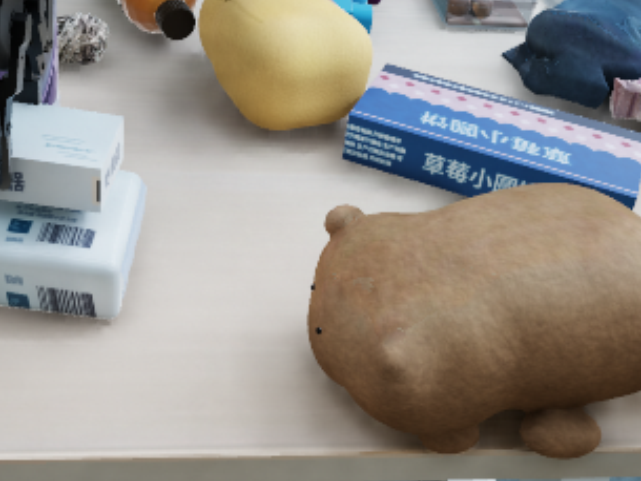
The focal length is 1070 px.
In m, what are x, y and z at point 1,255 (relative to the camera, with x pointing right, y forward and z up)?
(-0.184, 0.612, -0.008)

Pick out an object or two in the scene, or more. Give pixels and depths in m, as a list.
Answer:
- brown plush toy [614,318]: 0.555 m
- small white box [47,173]: 0.607 m

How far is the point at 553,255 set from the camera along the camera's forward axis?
0.563 metres

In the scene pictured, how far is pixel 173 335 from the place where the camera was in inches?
25.08

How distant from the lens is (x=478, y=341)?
54.7 centimetres

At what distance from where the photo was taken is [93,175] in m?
0.606

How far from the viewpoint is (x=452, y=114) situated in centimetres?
80.6

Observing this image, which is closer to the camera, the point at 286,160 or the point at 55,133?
the point at 55,133

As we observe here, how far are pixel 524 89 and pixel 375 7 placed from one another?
0.188m

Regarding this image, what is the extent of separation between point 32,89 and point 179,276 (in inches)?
5.81

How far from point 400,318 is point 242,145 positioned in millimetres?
301

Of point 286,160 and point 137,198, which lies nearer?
point 137,198

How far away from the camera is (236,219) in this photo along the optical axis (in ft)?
2.415

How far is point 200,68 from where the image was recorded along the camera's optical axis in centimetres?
90.2

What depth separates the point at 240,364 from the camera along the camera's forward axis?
62.4 centimetres

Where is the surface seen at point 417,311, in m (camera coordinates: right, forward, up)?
(0.050, 0.553, -0.037)

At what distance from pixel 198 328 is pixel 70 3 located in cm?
45.4

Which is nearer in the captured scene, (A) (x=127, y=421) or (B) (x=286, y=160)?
(A) (x=127, y=421)
